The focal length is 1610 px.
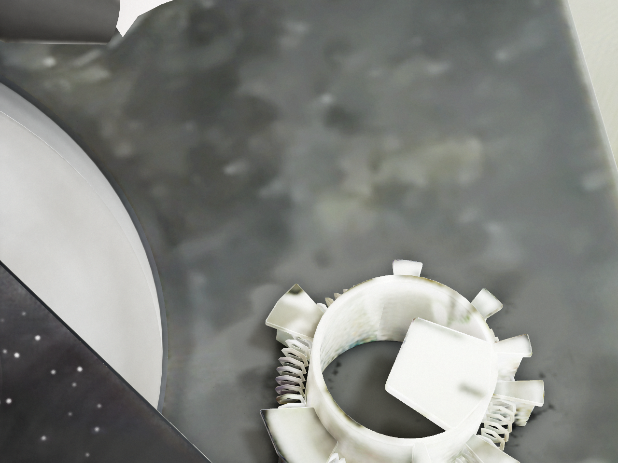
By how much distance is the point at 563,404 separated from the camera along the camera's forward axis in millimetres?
426

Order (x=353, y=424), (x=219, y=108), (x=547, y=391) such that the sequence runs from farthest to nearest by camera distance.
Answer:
1. (x=219, y=108)
2. (x=547, y=391)
3. (x=353, y=424)

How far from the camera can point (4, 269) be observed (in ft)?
1.241

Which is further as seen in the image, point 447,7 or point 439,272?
point 447,7

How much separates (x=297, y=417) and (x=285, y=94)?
11.1 cm

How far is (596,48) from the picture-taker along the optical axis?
0.770 meters

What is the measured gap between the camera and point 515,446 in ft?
1.375

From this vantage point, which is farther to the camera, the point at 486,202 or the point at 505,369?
the point at 486,202

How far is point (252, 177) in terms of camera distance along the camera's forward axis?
453 mm

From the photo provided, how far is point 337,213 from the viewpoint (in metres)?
0.449

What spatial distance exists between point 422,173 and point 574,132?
0.047 metres

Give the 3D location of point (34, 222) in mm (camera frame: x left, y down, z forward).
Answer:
(88, -3, 515)

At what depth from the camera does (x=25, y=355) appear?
37.1cm

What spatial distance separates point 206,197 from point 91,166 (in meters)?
0.035

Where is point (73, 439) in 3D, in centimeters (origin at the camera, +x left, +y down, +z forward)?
(5.3, 4.7, 36.5)

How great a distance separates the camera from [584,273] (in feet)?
1.460

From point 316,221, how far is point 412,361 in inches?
2.81
